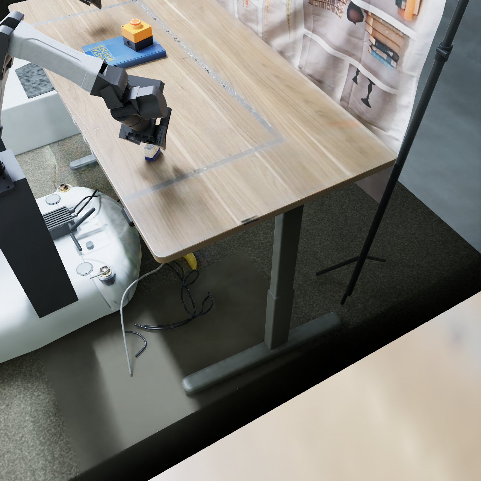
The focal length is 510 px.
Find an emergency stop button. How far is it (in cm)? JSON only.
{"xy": [138, 39], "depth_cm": 168.6}
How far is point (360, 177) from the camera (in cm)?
136.6
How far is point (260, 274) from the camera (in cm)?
220.1
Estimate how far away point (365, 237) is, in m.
2.339
